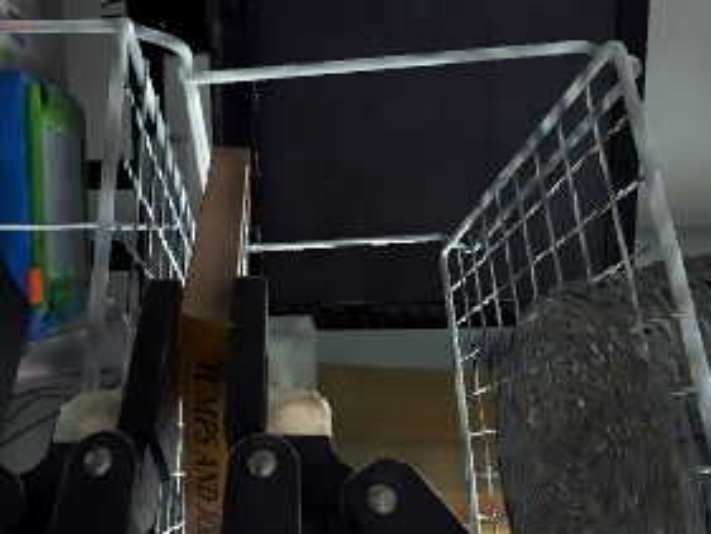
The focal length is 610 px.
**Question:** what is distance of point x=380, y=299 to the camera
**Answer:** About 949 millimetres

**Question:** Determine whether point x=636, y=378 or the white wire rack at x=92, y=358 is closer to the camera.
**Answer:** The white wire rack at x=92, y=358

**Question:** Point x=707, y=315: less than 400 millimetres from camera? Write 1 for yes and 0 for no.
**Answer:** 1

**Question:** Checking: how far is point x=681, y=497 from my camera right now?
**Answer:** About 226 millimetres

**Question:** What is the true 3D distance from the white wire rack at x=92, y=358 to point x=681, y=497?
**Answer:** About 203 millimetres

